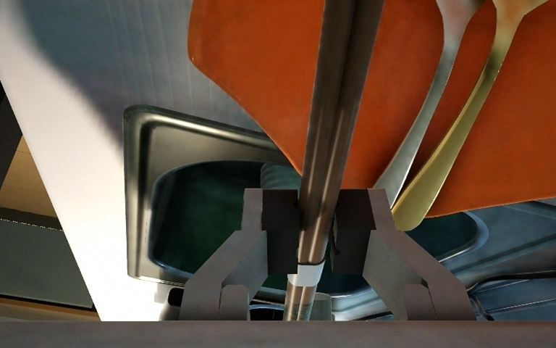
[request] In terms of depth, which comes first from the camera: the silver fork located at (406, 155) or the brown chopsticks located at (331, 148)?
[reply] the brown chopsticks
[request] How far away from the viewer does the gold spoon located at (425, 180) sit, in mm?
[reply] approx. 197 millimeters
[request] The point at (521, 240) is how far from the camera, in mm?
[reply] approx. 466 millimeters
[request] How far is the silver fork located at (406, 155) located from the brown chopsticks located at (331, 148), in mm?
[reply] approx. 103 millimeters
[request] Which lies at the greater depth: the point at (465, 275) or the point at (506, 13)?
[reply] the point at (465, 275)
